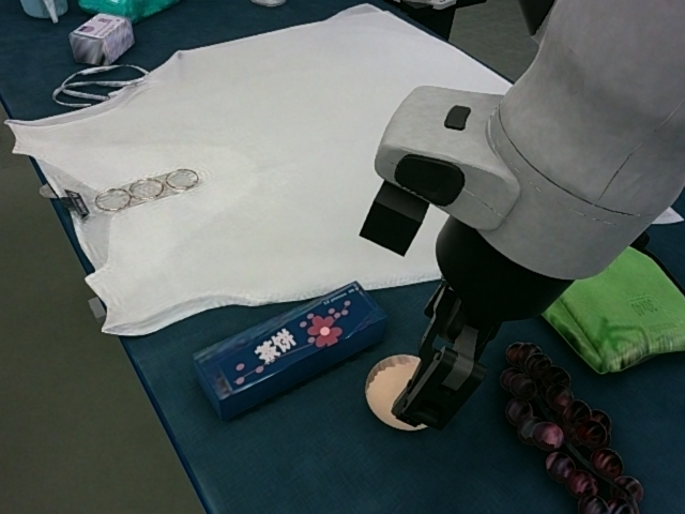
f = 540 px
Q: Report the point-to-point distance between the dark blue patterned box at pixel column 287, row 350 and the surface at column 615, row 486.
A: ~26.7 centimetres
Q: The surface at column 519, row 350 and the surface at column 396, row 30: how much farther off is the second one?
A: ~49.3 centimetres
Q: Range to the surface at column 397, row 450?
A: ~42.2 centimetres
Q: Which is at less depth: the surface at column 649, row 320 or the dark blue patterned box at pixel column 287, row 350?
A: the dark blue patterned box at pixel column 287, row 350
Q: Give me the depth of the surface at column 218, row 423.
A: ~42.6 centimetres
